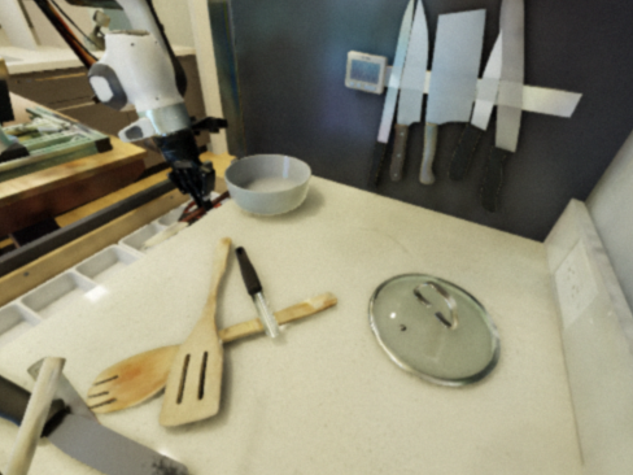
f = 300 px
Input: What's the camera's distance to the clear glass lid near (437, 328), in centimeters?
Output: Depth: 39.2cm.
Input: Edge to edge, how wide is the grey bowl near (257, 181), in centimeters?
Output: roughly 15.7cm
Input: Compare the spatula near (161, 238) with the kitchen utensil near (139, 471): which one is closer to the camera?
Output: The kitchen utensil sits closer.
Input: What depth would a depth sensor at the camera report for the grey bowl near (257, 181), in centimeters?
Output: The grey bowl near (257, 181) sits about 70.3cm away.
